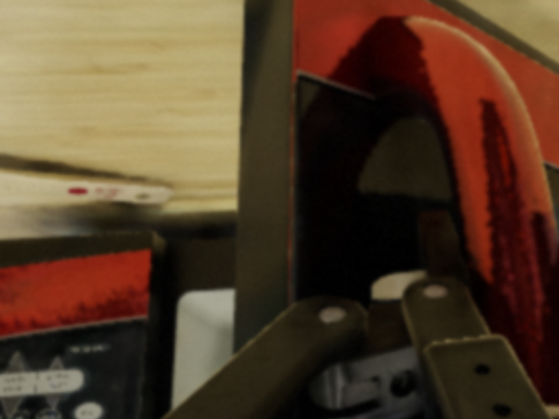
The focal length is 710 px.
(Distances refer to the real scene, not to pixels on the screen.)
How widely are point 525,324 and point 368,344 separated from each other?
0.030m

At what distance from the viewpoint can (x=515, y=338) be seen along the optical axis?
0.124 metres

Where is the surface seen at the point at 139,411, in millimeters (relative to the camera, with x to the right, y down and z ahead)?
(-73, 110, 411)

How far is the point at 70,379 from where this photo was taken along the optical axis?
0.423m

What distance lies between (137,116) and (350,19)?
0.652ft

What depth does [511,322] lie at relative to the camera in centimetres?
12.5

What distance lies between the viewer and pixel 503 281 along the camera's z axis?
0.128m

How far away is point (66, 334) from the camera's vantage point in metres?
0.432

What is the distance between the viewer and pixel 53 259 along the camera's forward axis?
449 mm

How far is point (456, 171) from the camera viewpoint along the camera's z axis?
0.473ft

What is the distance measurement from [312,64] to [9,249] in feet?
1.101

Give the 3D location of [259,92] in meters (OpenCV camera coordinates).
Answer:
(-0.004, -0.028, 0.176)

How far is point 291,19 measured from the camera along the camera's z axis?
17.1cm

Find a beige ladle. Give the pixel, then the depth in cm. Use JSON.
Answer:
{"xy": [84, 186], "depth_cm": 41.6}

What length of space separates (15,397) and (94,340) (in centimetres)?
4.9
